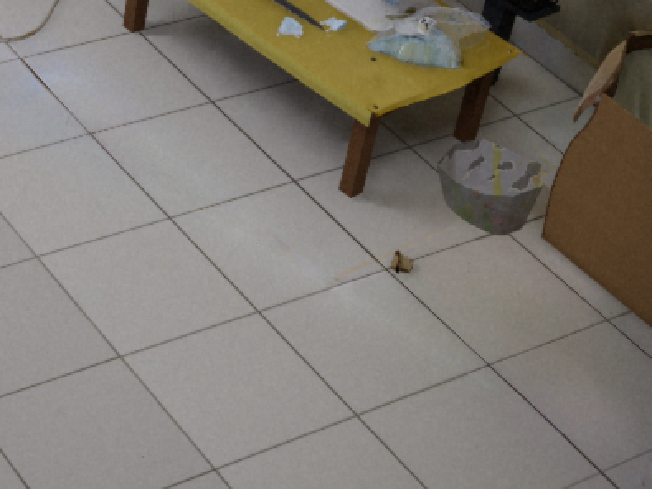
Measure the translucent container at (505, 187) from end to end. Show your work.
Real size ~ 21.2 cm
Opposite edges: (439, 160), (532, 207)
Apparent size = sqrt((532 - 439)**2 + (207 - 160)**2) = 104 px
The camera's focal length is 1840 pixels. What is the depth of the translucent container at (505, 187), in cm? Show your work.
Distance from the camera = focal length * real size / apparent size = 1840 * 21.2 / 104 = 375.1 cm
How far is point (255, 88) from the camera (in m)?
3.988
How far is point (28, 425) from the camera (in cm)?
307.9
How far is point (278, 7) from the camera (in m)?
3.813
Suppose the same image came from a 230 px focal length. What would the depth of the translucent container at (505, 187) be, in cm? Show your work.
Distance from the camera = focal length * real size / apparent size = 230 * 21.2 / 104 = 46.9 cm
